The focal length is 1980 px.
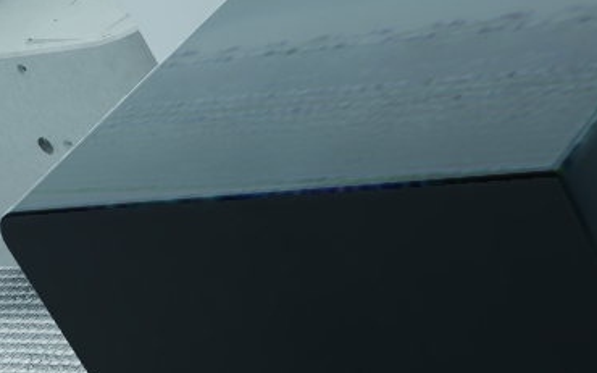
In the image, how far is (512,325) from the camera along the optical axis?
62.1cm

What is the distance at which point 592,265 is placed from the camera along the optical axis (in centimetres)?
58.3

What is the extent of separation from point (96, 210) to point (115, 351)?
76 millimetres

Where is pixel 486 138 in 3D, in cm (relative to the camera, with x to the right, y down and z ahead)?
(5.7, -1.5, 60.8)

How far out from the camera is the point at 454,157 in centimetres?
60.7

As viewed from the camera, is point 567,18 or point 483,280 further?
point 567,18

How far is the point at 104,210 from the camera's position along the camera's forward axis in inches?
27.91

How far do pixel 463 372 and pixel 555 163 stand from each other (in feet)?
0.34

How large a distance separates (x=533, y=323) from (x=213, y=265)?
0.423 ft

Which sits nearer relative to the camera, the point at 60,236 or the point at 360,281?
the point at 360,281

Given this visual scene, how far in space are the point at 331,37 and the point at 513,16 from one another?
0.290 ft

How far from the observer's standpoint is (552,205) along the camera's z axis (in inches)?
22.73

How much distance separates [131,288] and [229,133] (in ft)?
0.23

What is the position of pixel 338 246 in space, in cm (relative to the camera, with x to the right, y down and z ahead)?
(1.3, 1.9, 64.6)

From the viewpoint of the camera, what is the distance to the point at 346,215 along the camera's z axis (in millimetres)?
633

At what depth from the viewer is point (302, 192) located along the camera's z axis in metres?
0.64

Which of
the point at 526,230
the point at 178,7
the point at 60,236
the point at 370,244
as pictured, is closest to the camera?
the point at 526,230

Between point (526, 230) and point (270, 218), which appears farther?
point (270, 218)

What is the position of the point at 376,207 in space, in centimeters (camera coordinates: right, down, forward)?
(2.5, 0.7, 62.2)

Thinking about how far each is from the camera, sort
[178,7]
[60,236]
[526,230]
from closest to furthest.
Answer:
[526,230] → [60,236] → [178,7]

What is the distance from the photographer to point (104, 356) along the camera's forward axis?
30.39 inches

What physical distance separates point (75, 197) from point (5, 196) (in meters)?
0.76

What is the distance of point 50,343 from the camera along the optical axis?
1550mm
